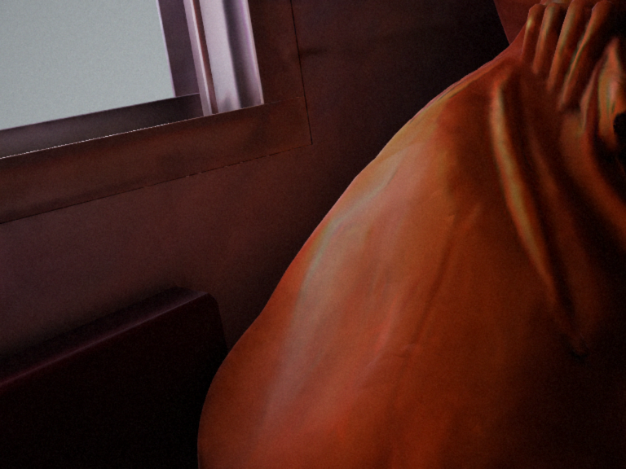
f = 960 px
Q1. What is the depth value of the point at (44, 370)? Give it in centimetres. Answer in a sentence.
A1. The depth of the point at (44, 370) is 47.0 centimeters.

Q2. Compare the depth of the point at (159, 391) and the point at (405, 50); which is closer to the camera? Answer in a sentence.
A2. The point at (159, 391) and the point at (405, 50) differ in depth, and the closer of them is the point at (159, 391).

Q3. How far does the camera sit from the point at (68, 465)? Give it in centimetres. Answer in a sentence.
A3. From the viewpoint of this photo, the point at (68, 465) is 48.1 centimeters away.

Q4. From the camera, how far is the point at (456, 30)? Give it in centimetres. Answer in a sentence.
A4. The camera depth at the point at (456, 30) is 73.3 centimeters.

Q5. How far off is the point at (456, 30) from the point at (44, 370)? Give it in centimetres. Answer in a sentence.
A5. The point at (44, 370) and the point at (456, 30) are 42.0 centimeters apart.

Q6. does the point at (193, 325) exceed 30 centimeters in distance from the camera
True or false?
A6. true

